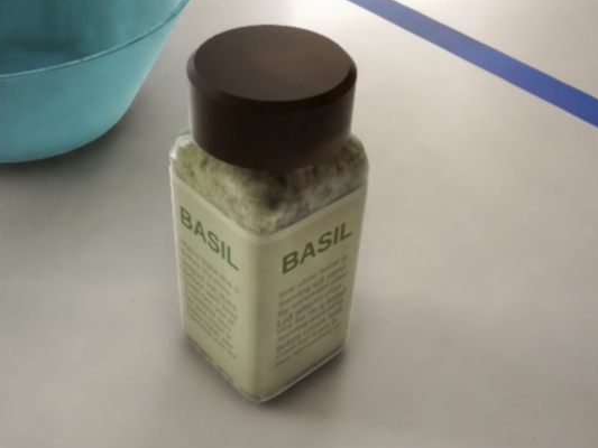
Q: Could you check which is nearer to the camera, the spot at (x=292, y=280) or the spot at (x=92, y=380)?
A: spot at (x=292, y=280)
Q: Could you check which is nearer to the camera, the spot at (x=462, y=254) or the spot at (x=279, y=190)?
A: spot at (x=279, y=190)
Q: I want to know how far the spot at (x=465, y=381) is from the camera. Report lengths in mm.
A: 260
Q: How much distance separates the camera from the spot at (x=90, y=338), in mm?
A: 264
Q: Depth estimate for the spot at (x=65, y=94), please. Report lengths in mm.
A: 288
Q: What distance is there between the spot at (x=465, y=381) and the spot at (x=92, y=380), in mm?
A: 123
